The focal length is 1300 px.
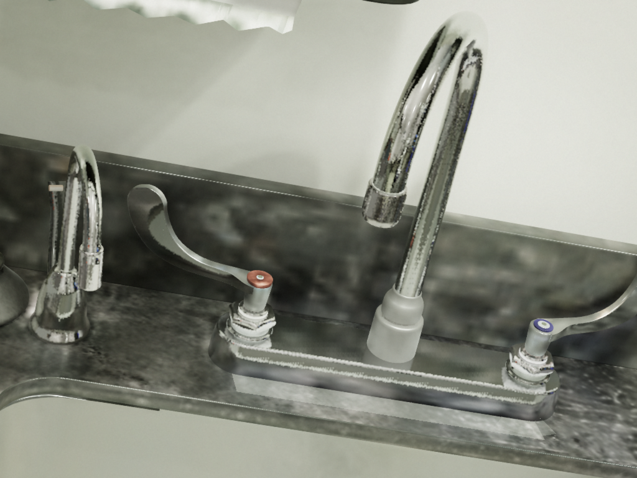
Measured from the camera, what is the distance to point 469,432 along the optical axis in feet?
2.965

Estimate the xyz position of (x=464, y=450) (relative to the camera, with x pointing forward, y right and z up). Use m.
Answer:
(0.899, 0.101, -0.146)

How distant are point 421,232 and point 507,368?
0.135m

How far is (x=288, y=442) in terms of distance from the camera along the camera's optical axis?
2.940 ft

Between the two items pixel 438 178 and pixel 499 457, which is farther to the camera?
pixel 499 457

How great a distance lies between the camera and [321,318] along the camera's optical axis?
985 millimetres

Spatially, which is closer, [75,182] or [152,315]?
[75,182]

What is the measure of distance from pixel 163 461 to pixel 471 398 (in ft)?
0.720

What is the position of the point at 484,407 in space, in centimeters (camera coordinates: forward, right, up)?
(92.2, 11.7, -11.9)

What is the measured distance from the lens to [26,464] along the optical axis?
89.8 cm

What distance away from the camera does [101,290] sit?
0.960 m

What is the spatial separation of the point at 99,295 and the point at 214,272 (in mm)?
106

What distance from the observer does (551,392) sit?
0.923m

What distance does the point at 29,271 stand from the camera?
96.3 centimetres

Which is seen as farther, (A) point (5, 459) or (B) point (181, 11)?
(A) point (5, 459)

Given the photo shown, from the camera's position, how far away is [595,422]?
943mm

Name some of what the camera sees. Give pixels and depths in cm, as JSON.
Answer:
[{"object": "faucet spout", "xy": [397, 161], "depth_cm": 70.4}, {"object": "faucet handle", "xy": [613, 318], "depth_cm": 94.4}]

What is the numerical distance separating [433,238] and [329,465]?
17.6cm
